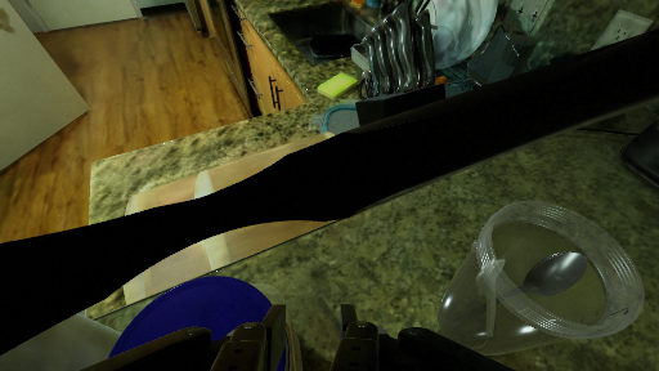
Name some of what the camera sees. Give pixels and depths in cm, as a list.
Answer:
- metal spoon (537,280): 24.6 cm
- knife block (408,41): 48.0 cm

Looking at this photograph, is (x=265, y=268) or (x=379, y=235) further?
(x=379, y=235)

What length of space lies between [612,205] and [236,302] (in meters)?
0.60

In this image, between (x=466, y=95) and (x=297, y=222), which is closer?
(x=466, y=95)

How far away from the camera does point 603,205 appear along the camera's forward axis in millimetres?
473

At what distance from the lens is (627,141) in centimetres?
57.5

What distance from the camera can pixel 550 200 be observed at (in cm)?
47.9

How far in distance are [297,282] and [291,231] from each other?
0.532ft

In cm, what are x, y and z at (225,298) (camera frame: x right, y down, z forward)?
(-7.4, 8.0, 20.4)

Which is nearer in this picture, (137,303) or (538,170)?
(137,303)

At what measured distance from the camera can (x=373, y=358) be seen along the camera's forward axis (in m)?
0.08

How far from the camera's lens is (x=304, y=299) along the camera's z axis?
37.3 cm

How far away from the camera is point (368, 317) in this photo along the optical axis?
0.36 metres

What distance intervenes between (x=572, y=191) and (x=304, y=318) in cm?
49.4

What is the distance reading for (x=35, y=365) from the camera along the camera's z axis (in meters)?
0.16

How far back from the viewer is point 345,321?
0.12 m

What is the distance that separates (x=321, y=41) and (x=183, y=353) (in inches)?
57.03

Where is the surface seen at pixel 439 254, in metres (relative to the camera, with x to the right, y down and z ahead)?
(0.160, 0.100, 0.415)
